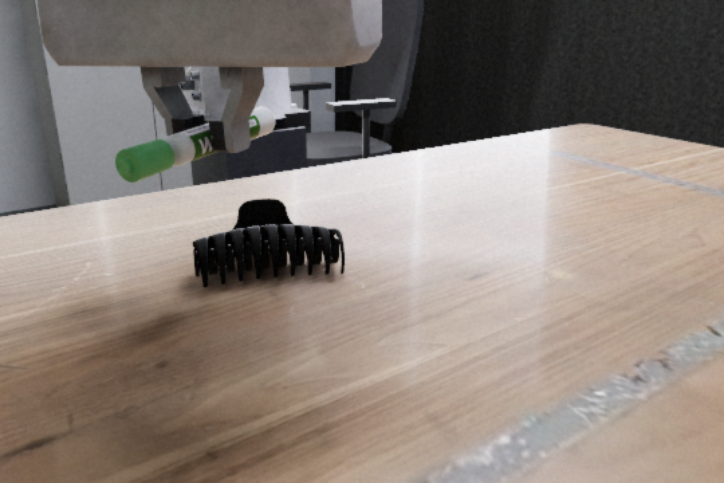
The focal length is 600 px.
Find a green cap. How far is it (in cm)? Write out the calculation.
Location: (130, 167)
Opposite edges: (116, 169), (174, 152)
Apparent size = √((174 - 116)² + (169 - 152)²) = 60 px
Real size ≈ 3.0 cm
Depth = focal length × real size / apparent size = 600 × 3.0 / 60 = 30.0 cm
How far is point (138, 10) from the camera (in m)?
0.31
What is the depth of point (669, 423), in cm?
27.6
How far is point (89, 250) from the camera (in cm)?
46.8
